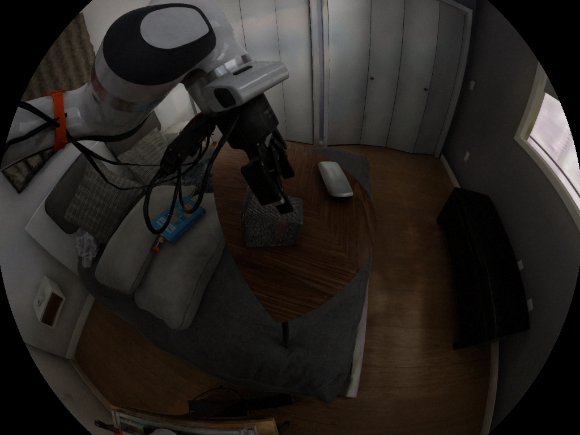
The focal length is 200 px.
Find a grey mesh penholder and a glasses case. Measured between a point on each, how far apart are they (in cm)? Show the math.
Grey mesh penholder: at (245, 235), depth ≈ 36.4 cm
Glasses case: at (336, 184), depth ≈ 48.9 cm
Difference across the image ≈ 22.8 cm
Depth difference = 48.9 - 36.4 = 12.5 cm
Distance = √(difference across the image² + depth difference²) = √(22.8² + 12.5²) = 26.0 cm
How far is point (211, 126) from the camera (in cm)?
22.4
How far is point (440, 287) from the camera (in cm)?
119.6
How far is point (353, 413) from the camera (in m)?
0.750
